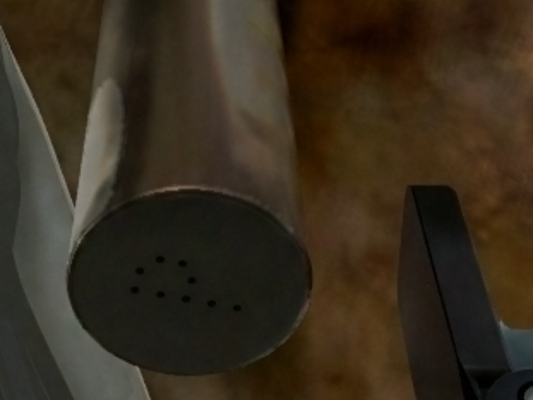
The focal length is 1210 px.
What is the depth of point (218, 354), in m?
0.166
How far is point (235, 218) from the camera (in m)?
0.155
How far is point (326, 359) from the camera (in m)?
0.256
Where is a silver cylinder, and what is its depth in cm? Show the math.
Position in the image: (211, 141)
Edges: (84, 151), (296, 151)
Size in pixels = 296 − 84 = 212 px
True size ≈ 3.1 cm
Distance = focal length × true size ÷ size in pixels = 1210 × 3.1 ÷ 212 = 17.7 cm
